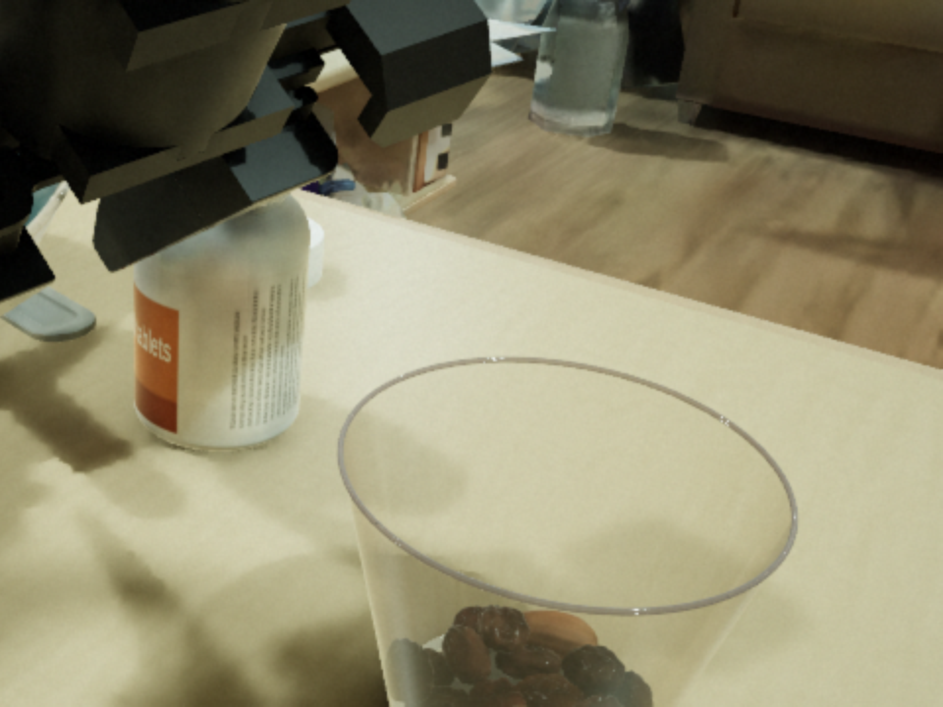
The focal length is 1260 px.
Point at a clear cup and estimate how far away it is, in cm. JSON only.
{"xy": [456, 442], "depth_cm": 28.6}
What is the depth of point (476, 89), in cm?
30.3
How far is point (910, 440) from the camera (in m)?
0.40
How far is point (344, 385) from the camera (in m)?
0.41
